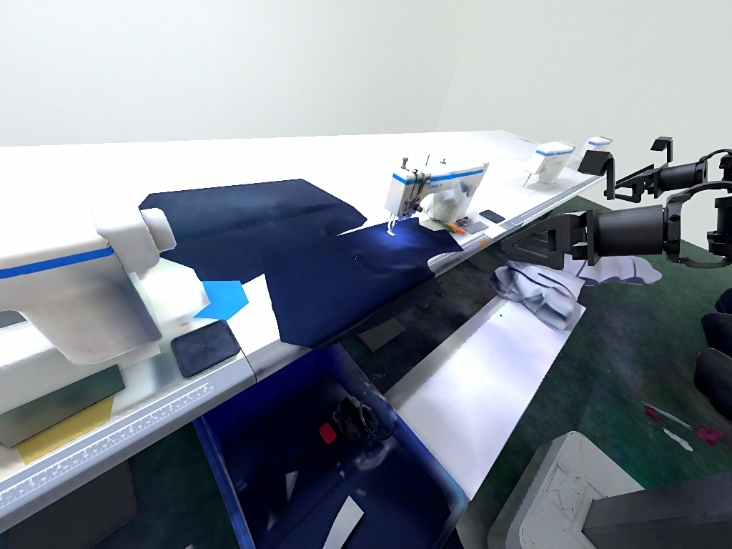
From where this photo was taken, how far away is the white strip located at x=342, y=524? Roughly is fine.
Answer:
about 56 cm
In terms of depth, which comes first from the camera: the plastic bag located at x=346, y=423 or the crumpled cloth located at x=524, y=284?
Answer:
the plastic bag
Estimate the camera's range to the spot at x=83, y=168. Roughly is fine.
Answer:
about 89 cm
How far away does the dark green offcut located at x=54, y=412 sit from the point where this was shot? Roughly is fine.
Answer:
about 39 cm
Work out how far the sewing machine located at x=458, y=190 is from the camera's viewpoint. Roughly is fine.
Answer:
about 98 cm
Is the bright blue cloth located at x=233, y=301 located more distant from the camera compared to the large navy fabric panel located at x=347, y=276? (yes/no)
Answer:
no
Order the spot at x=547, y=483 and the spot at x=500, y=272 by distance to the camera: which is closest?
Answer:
the spot at x=547, y=483
